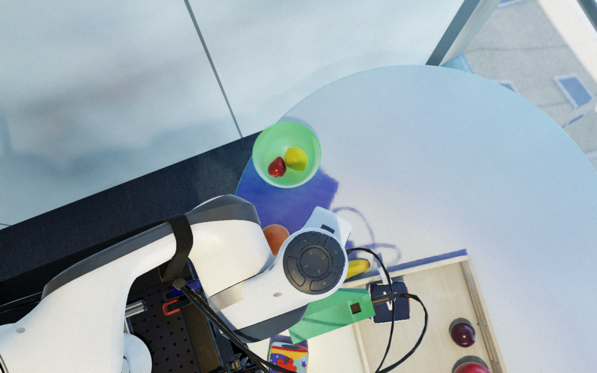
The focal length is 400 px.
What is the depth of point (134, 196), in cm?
201.6
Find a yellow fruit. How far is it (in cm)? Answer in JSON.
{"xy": [297, 159], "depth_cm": 89.8}
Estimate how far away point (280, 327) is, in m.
0.465
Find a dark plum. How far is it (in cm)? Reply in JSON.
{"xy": [459, 331], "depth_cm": 82.9}
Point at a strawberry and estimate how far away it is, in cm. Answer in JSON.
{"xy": [275, 165], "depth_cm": 90.1}
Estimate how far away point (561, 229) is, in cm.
92.6
